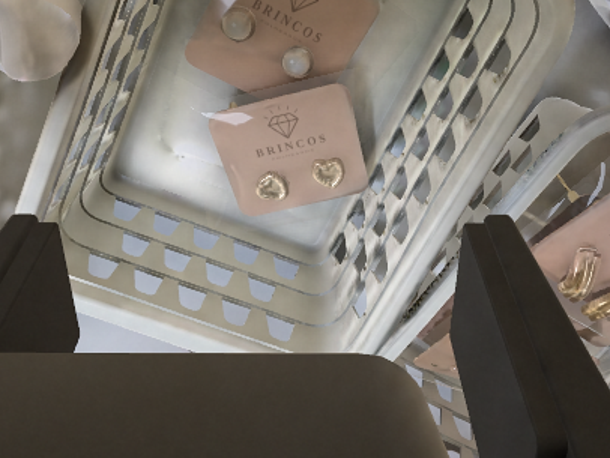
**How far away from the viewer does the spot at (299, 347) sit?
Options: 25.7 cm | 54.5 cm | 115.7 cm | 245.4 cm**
25.7 cm

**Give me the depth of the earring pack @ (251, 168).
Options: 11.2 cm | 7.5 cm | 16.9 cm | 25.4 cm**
25.4 cm

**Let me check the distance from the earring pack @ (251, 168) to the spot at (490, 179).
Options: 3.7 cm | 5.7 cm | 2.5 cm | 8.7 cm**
8.7 cm

